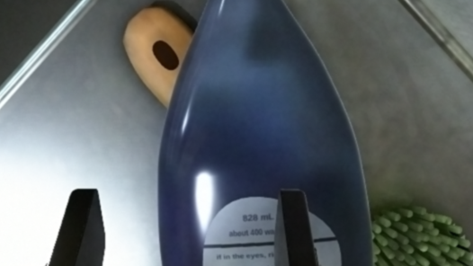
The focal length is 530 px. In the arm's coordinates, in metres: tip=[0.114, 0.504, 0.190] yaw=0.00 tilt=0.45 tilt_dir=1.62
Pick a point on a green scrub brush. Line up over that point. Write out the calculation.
Green scrub brush: at (411, 251)
Spot straight below the gripper: (204, 151)
Offset right in the picture ≈ 0.111 m
Offset up in the picture ≈ -0.060 m
Picture right, in the arm's axes = (cos(yaw), sin(yaw)) = (cos(0.00), sin(0.00)) = (1.000, 0.000)
Picture up, in the arm's axes = (-sin(yaw), cos(yaw)) = (0.000, 1.000)
Move = offset right × picture right + offset up × picture up = 0.111 × (1.000, 0.000) + (-0.060) × (0.000, 1.000) = (0.111, -0.060) m
Goal = tip + move = (0.114, 0.504) + (0.111, -0.060) = (0.225, 0.444) m
Length of the move = √(0.111² + (-0.060)²) = 0.126 m
Lined up before the move (within 0.02 m)? 0.126 ≥ 0.02, so no
